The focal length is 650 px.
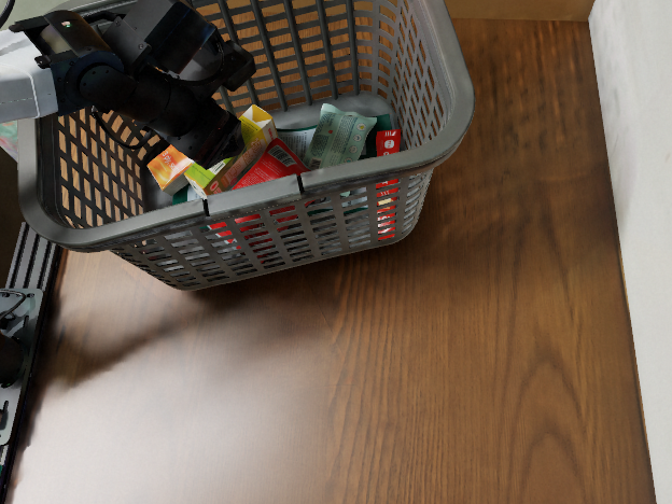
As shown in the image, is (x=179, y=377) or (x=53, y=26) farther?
(x=179, y=377)

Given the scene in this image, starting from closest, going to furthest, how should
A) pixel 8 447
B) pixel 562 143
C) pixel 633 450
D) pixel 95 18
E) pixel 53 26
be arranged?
1. pixel 53 26
2. pixel 95 18
3. pixel 633 450
4. pixel 8 447
5. pixel 562 143

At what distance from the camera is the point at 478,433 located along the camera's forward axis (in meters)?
0.749

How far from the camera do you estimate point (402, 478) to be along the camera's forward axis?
737 millimetres

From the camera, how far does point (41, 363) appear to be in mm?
835

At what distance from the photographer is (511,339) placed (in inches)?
31.00

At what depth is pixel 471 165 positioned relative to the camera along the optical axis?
2.908 ft

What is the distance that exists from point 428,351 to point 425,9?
392mm

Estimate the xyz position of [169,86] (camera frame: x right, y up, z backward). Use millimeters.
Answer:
(-169, 168, -650)

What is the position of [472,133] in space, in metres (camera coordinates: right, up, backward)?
(0.189, 0.166, -0.906)

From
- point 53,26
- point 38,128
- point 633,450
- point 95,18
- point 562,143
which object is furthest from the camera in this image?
point 562,143

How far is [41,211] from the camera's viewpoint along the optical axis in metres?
0.595

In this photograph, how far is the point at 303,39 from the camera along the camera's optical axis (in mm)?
798

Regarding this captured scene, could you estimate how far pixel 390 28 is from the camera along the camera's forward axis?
0.994 metres

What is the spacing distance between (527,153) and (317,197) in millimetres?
381

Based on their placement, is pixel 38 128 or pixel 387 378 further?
pixel 387 378

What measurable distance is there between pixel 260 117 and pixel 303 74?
82 millimetres

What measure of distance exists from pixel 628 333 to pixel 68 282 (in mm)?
721

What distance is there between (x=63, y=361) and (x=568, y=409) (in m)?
0.627

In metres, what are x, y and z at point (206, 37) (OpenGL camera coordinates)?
(-0.125, 0.207, -0.618)

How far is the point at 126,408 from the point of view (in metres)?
0.800

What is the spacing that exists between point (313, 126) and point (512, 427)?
0.460m

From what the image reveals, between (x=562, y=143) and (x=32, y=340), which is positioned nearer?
(x=32, y=340)
